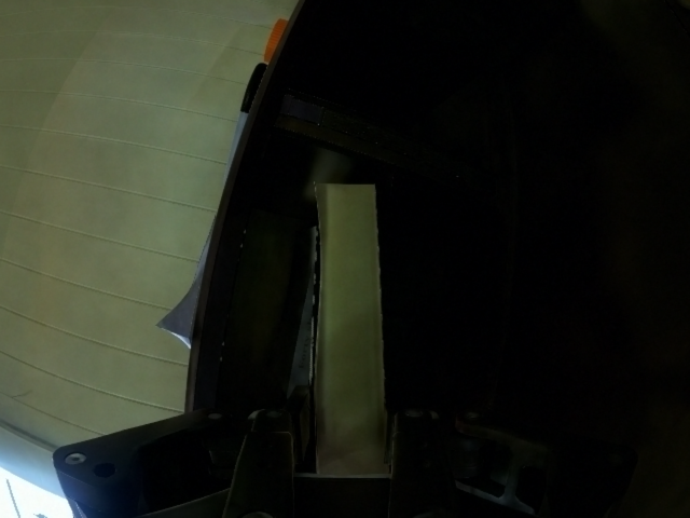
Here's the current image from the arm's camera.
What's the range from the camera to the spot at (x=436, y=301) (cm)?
35.6 cm
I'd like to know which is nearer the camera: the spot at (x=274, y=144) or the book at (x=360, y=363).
The book at (x=360, y=363)
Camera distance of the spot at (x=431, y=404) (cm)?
31.3 cm
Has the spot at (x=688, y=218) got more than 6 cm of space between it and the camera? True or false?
True
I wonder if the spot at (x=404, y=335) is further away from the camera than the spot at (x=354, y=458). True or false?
True
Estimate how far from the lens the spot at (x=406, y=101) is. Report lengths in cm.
43.6 cm
